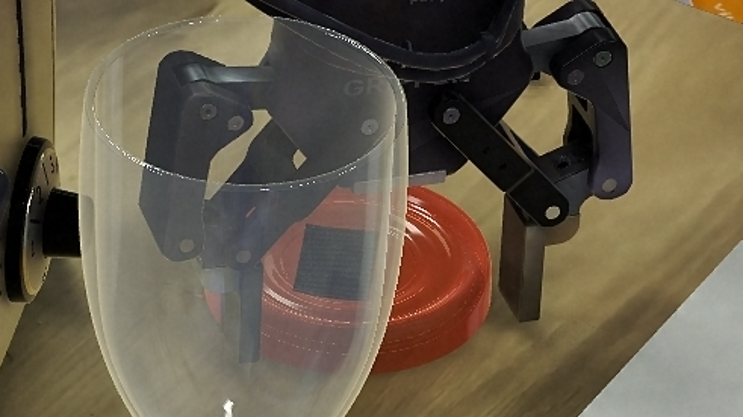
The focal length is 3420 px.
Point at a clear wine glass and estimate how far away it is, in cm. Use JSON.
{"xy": [202, 219], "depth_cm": 80.4}
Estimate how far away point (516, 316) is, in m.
1.092
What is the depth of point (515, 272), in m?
1.087
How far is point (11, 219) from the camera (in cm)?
103.5
